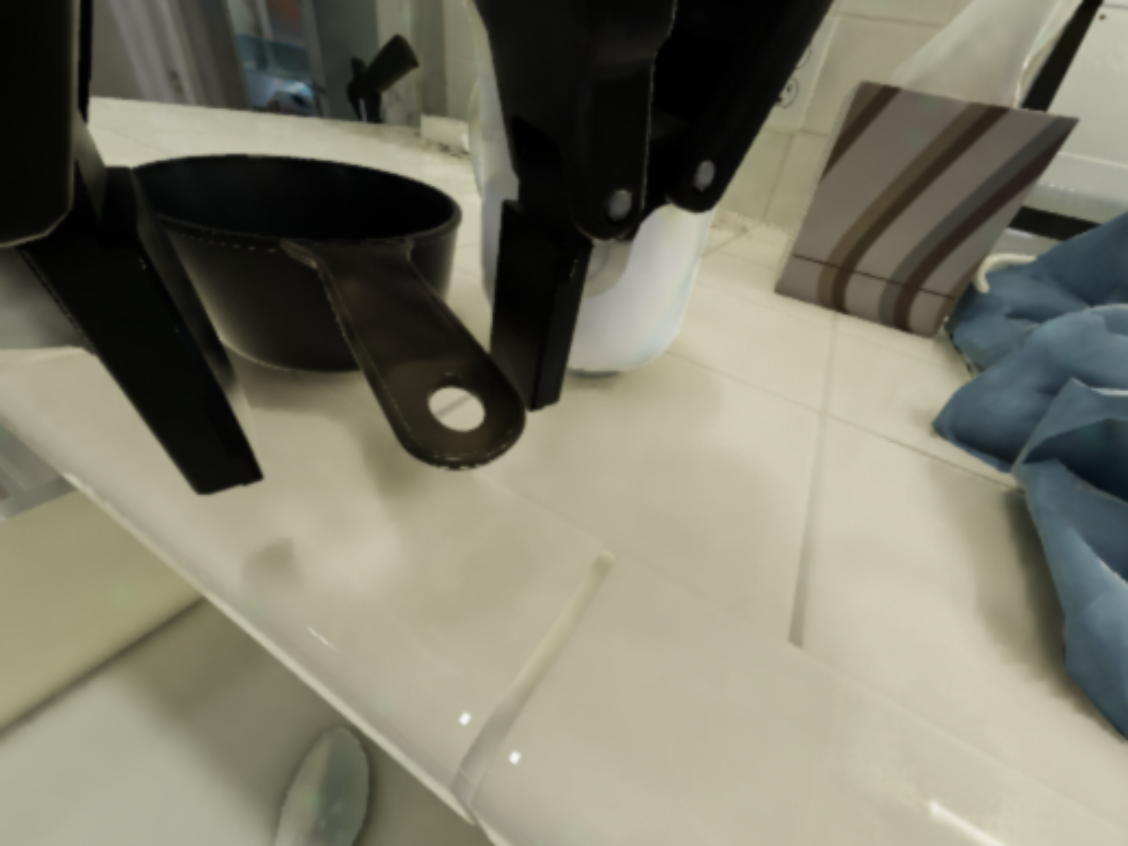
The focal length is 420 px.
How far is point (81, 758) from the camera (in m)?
0.17
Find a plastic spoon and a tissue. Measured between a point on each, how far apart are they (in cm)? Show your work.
Plastic spoon: pixel (306, 829), depth ≈ 16.2 cm
Tissue: pixel (1018, 16), depth ≈ 23.0 cm
Offset in the image plane ≈ 50.4 cm
Depth offset = 23.0 - 16.2 = 6.8 cm
Distance = sqrt(offset in the image plane^2 + depth offset^2) = sqrt(50.4^2 + 6.8^2) = 50.9 cm
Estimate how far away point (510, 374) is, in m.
0.09
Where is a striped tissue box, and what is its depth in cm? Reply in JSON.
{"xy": [881, 207], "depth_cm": 26.0}
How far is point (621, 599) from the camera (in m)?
0.09
